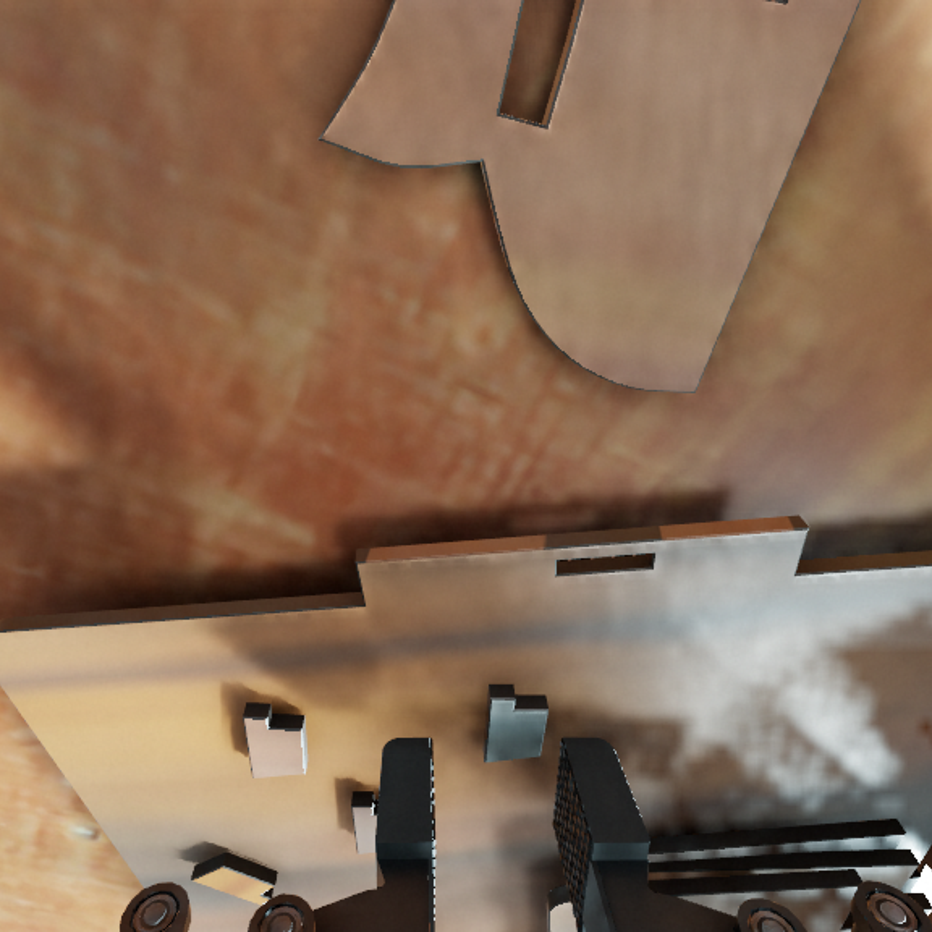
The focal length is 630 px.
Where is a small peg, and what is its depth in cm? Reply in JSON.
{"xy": [520, 724], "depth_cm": 10.2}
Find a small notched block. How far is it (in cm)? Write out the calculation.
Position in the image: (235, 871)
Opposite edges: (200, 863), (273, 889)
Apparent size = sqrt((273 - 200)^2 + (889 - 863)^2) = 77 px
Real size ≈ 1.6 cm
Distance = focal length * real size / apparent size = 630 * 1.6 / 77 = 13.1 cm
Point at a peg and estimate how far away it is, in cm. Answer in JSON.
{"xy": [287, 751], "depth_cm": 10.6}
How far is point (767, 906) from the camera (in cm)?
7.4
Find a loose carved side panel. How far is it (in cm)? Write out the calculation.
Position in the image: (712, 115)
Opposite edges: (377, 39), (773, 207)
Apparent size = sqrt((773 - 377)^2 + (207 - 39)^2) = 430 px
Real size ≈ 4.8 cm
Distance = focal length * real size / apparent size = 630 * 4.8 / 430 = 7.0 cm
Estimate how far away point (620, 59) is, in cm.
6.5
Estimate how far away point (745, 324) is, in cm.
8.4
